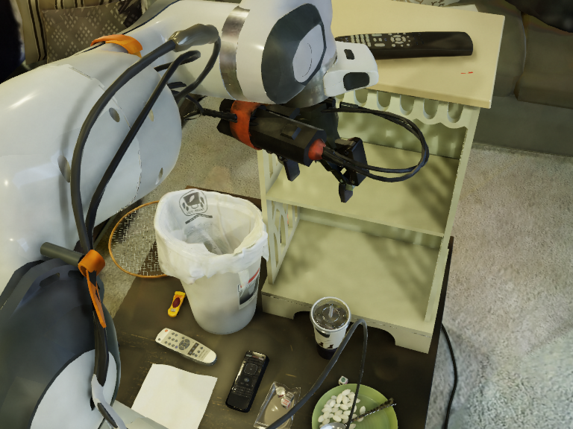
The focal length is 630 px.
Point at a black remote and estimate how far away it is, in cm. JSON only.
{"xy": [423, 44], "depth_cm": 103.3}
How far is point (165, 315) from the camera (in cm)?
160.4
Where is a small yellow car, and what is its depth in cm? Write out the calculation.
Pixel: (174, 307)
Endpoints: (171, 317), (181, 292)
Size in the image = √((181 − 171)² + (317 − 292)²) = 27 px
Real size ≈ 7.2 cm
Distance from the camera = focal length × real size ÷ size in the image = 630 × 7.2 ÷ 27 = 168.0 cm
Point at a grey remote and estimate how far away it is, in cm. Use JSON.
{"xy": [187, 343], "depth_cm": 151.9}
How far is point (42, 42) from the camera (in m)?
2.328
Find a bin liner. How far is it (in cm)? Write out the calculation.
Pixel: (232, 220)
Endpoints: (153, 225), (269, 255)
Size in the image = √((269 − 153)² + (255 − 225)²) = 120 px
Real size ≈ 26.2 cm
Distance from the camera = focal length × real size ÷ size in the image = 630 × 26.2 ÷ 120 = 137.6 cm
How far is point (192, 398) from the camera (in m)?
1.444
